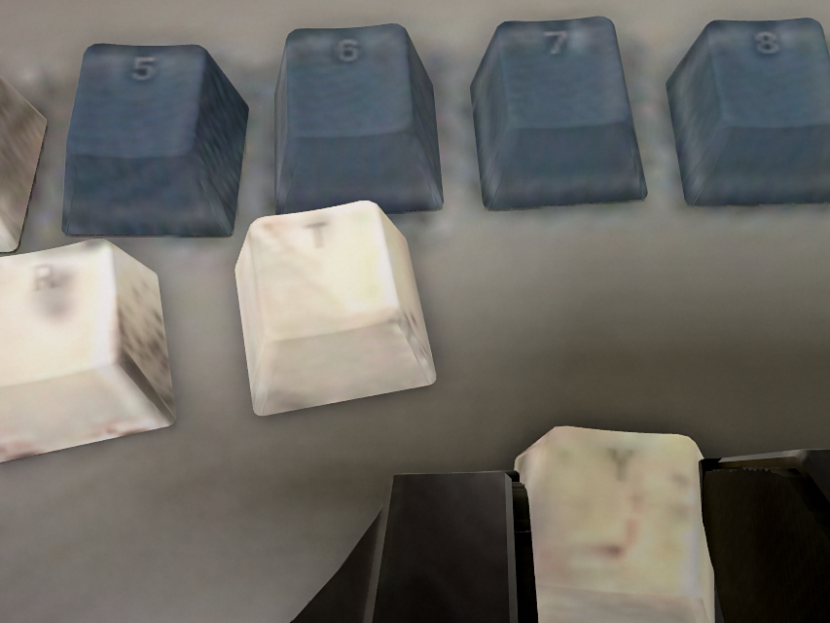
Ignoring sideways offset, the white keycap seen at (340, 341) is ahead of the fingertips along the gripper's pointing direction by 13 millimetres.
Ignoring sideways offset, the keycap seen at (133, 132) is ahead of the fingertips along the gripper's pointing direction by 27 millimetres.
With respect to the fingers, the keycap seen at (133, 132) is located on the left.
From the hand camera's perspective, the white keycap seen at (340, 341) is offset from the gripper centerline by 11 millimetres up.
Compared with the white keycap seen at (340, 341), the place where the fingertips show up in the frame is lower.
